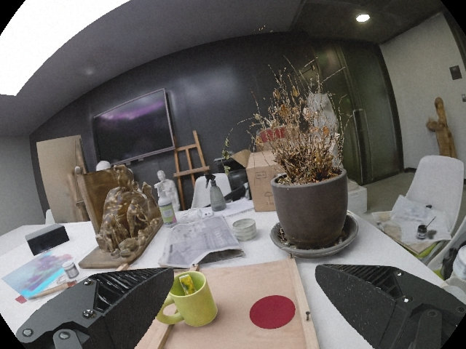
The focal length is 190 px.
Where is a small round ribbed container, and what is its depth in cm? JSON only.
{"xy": [246, 230], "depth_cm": 60.7}
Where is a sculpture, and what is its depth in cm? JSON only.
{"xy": [113, 206], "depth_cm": 69.6}
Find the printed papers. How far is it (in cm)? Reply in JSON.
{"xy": [201, 236], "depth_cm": 69.3}
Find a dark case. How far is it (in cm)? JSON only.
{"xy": [38, 243], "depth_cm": 62.9}
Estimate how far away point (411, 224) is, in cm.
67.0
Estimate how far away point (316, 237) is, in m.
0.44
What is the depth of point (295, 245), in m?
0.51
